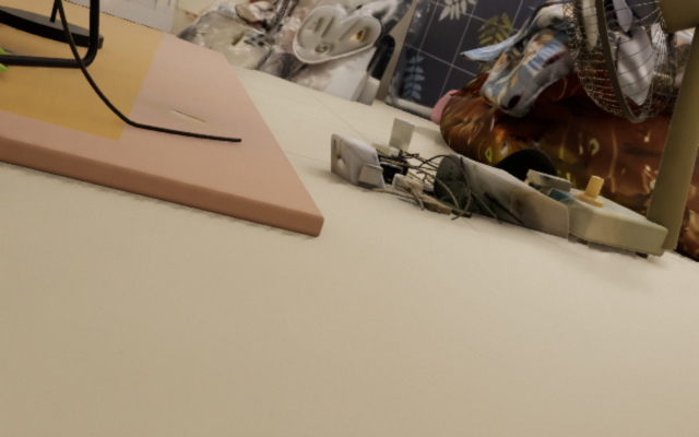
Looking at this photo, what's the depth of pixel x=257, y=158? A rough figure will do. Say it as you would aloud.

Ninety-three centimetres

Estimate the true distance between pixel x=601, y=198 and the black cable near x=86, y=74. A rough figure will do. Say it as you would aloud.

One hundred ten centimetres

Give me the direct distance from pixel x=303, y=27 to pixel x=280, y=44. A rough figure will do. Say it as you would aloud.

Twelve centimetres

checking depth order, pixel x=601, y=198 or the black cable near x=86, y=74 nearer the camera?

The black cable near x=86, y=74

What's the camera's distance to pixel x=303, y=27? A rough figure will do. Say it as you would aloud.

Two hundred seventy-seven centimetres

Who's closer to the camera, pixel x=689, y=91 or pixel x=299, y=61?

Pixel x=689, y=91

